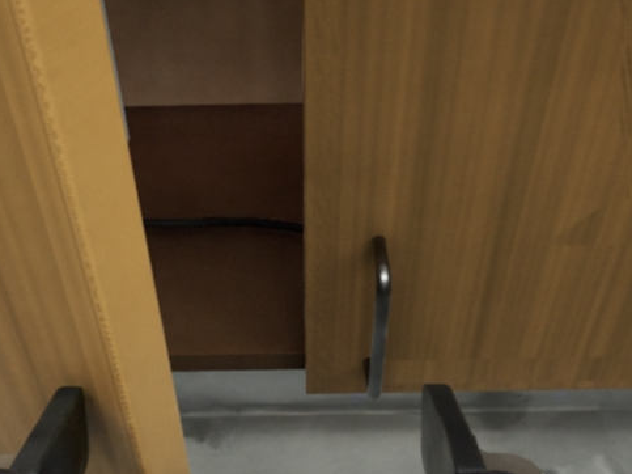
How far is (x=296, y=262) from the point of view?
1.821 ft

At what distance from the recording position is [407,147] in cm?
35.7

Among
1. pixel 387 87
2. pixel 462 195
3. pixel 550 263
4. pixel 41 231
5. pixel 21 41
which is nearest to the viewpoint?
pixel 21 41

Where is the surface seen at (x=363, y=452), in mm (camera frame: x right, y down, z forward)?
(65, 298, 1017)

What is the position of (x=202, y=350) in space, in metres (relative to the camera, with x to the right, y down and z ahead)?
(-0.077, 0.076, 0.489)

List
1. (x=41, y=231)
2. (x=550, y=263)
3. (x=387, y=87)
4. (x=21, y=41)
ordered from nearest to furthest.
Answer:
(x=21, y=41) → (x=41, y=231) → (x=387, y=87) → (x=550, y=263)

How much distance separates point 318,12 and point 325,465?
80.4 cm

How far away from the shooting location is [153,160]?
2.154 feet

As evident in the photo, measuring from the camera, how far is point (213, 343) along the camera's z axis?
49.4 cm

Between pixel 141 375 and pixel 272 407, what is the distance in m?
0.905

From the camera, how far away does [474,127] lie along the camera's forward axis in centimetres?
35.1

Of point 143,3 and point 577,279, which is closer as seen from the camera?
point 577,279

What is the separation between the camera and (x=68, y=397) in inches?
6.88

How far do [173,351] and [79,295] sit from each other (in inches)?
13.54

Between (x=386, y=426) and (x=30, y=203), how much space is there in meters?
0.963

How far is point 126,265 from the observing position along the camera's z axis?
158 mm

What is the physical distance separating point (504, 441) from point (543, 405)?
0.291 ft

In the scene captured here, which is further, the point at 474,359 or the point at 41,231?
the point at 474,359

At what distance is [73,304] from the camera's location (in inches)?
6.18

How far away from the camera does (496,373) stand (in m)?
0.476

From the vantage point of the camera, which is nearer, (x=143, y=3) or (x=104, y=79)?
(x=104, y=79)

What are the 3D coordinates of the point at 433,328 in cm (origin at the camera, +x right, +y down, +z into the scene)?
(7.1, 5.5, 44.5)

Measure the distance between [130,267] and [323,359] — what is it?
0.313 metres
